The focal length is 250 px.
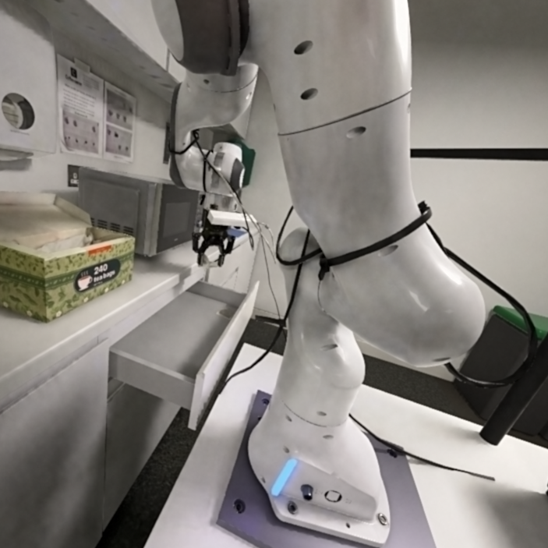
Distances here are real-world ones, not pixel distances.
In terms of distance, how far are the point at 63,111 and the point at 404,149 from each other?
1.109 meters

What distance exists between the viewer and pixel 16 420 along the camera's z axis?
316mm

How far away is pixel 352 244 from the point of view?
0.251m

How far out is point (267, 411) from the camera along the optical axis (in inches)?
16.61

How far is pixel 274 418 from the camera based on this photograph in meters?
0.394

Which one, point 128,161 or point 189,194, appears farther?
point 128,161

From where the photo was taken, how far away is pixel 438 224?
2089 mm

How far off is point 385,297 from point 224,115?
0.359 m

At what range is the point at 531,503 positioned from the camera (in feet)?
1.845

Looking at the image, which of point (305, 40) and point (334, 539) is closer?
point (305, 40)

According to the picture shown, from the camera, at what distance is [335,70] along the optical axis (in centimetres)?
18.3

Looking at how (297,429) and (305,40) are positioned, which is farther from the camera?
(297,429)

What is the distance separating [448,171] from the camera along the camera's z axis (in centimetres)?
198.4

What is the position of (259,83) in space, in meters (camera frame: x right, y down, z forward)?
(-0.159, -1.467, 1.903)

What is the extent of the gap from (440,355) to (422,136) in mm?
2133

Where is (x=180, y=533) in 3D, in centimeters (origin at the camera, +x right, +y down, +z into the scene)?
(-13.2, 34.4, 32.6)

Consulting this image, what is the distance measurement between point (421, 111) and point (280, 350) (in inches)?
77.39
